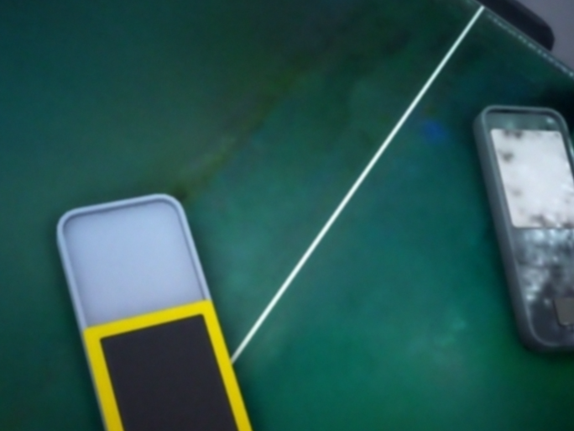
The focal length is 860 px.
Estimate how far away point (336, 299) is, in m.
0.36
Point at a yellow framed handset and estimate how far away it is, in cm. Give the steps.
Location: (133, 317)
Edges: (87, 360), (219, 326)
Size in pixels = √((219 − 87)² + (360 − 326)²) = 136 px
Actual size ≈ 5.1 cm
Distance = focal length × actual size / size in pixels = 860 × 5.1 / 136 = 32.2 cm
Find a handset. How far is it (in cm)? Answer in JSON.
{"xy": [513, 143], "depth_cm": 40.8}
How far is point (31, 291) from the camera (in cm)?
32.7
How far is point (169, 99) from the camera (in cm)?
37.8
